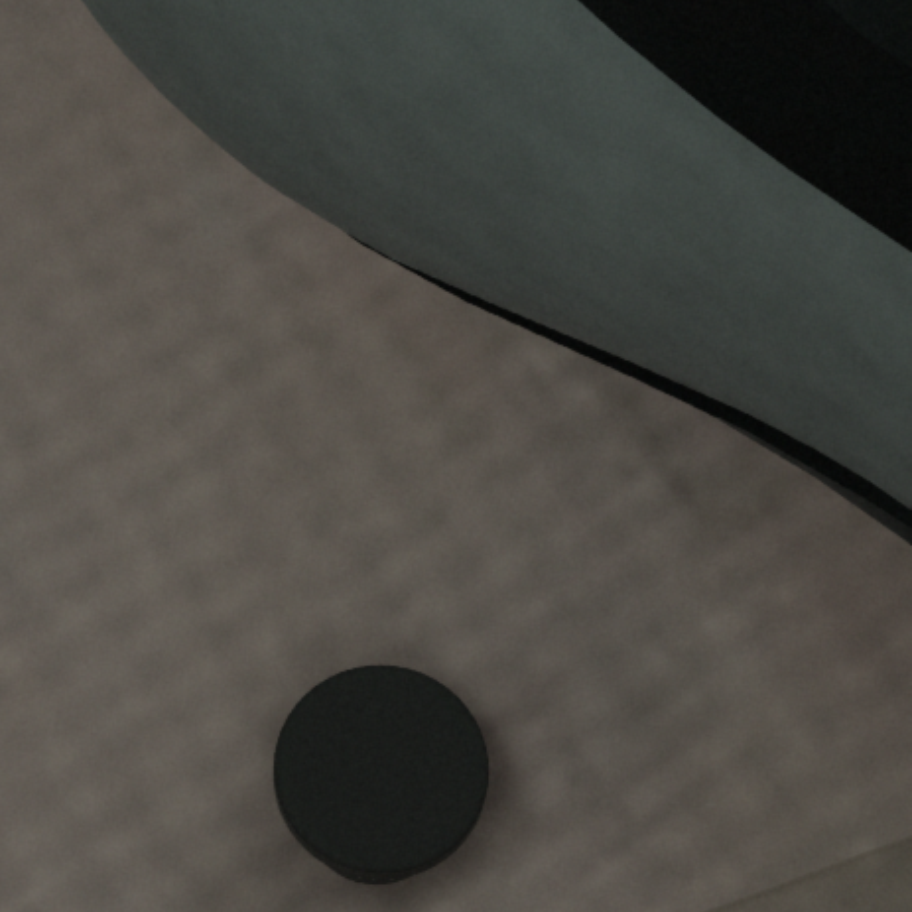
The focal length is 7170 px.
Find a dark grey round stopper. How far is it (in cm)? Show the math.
Location: (398, 777)
Opposite edges: (381, 665), (381, 884)
Apparent size = 884 - 665 = 219 px
True size ≈ 3.1 cm
Distance from the camera = focal length · true size / apparent size = 7170 · 3.1 / 219 = 101.5 cm
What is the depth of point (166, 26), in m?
0.48
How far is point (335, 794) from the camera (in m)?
1.01
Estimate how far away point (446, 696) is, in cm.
101.5
